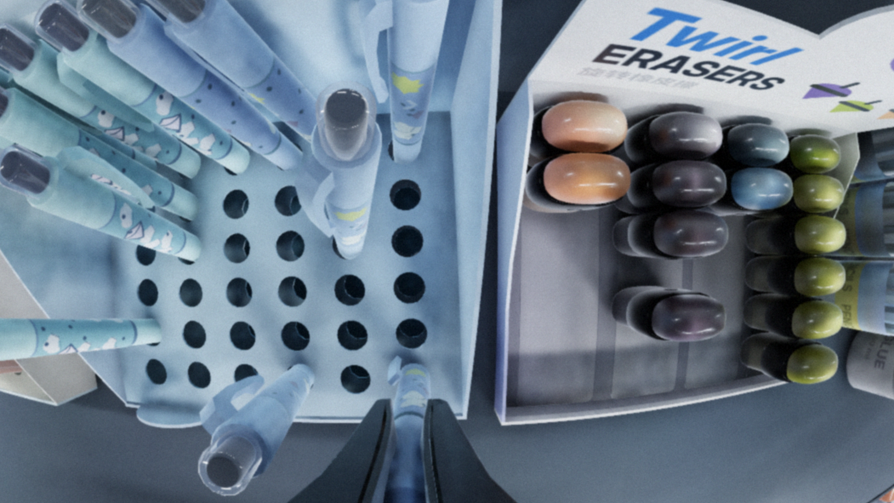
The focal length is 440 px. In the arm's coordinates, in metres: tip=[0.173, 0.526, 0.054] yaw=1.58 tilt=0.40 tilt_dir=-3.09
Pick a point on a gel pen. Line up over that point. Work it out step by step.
Gel pen: pixel (248, 59)
Going straight down, the gripper lands at: (415, 353)
Error right in the picture ≈ -0.031 m
Error up in the picture ≈ 0.078 m
Picture right, in the arm's axes = (cos(yaw), sin(yaw)) = (cos(1.58), sin(1.58)) = (-0.009, 1.000)
Picture up, in the arm's axes = (-sin(yaw), cos(yaw)) = (-1.000, -0.009)
Move = error right * picture right + error up * picture up = -0.031 * (-0.009, 1.000) + 0.078 * (-1.000, -0.009) = (-0.078, -0.032) m
Target = tip + move = (0.173, 0.526) + (-0.078, -0.032) = (0.095, 0.494) m
Distance to move = sqrt((-0.078)^2 + (-0.032)^2) = 0.084 m
Lined up to begin with (within 0.02 m)? 0.084 >= 0.02, so no
